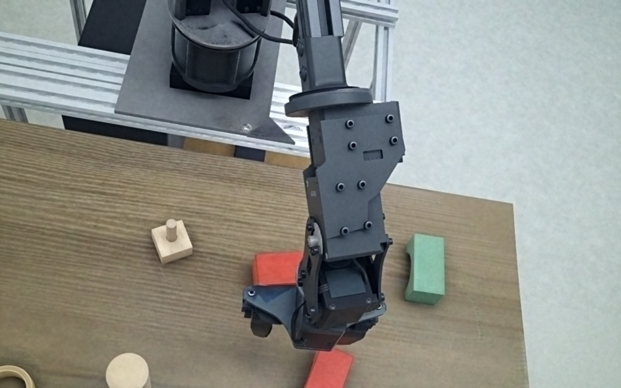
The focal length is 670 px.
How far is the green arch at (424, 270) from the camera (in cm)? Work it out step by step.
Actual span ≈ 6.5 cm
Edges: (424, 304), (425, 235)
Apparent span = √((425 - 424)² + (304 - 235)²) = 69 px
Distance = focal length × actual span / apparent span = 670 × 6.5 / 69 = 63.1 cm
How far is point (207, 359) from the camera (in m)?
0.579
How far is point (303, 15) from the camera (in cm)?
37.4
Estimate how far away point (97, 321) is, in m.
0.578
